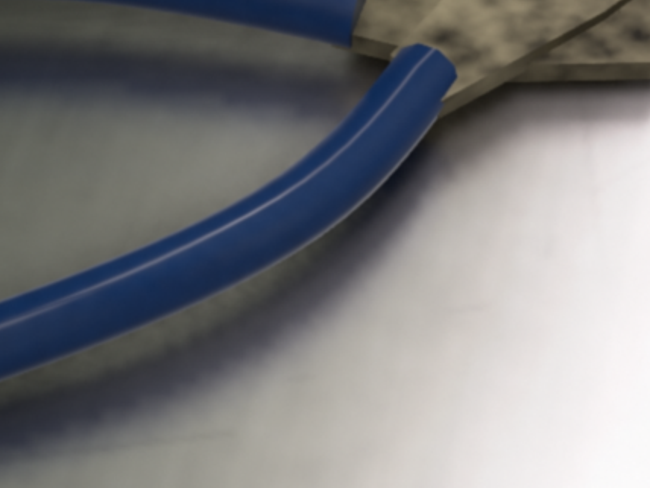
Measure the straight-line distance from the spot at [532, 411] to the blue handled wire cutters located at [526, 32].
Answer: around 6 cm
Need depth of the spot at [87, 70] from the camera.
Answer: around 51 cm
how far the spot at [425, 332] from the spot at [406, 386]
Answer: around 1 cm
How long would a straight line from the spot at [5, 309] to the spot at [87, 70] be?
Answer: around 6 cm
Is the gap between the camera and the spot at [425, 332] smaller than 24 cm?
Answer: nope
